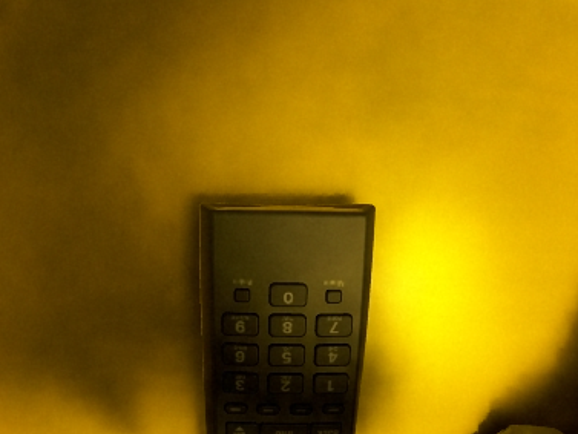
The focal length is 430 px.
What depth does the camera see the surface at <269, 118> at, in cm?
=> I'd estimate 14.3 cm.
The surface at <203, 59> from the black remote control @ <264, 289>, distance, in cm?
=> About 8.3 cm apart.
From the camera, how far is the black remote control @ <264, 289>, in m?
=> Looks like 0.120 m.
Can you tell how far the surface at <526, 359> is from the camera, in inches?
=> About 5.9 in.
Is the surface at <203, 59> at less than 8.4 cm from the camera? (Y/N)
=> N
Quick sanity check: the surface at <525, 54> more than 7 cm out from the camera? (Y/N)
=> Y
